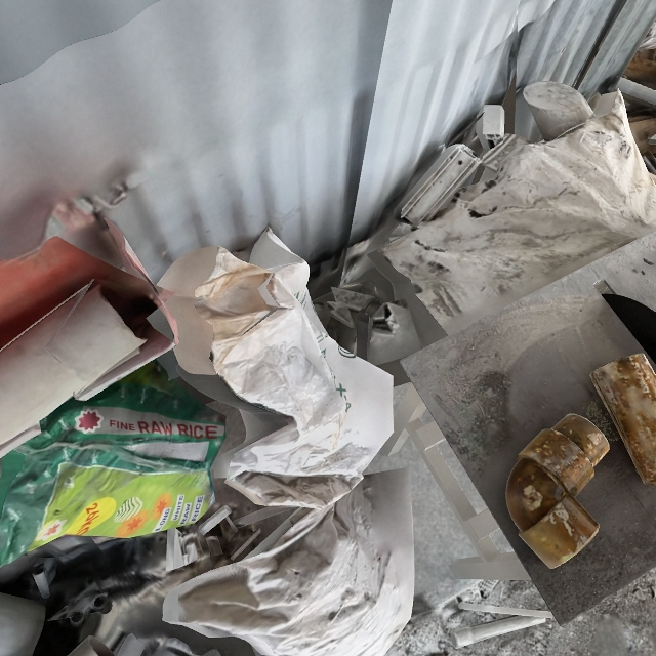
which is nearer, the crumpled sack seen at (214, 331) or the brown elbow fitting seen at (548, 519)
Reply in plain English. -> Pretty sure it's the brown elbow fitting.
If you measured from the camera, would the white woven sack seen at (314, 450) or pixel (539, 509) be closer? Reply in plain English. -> Looks like pixel (539, 509).
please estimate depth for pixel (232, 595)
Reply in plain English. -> The depth is 111.5 centimetres.
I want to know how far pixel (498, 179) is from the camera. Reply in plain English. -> Approximately 132.5 centimetres.
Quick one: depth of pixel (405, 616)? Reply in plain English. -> I'd estimate 127.3 centimetres.
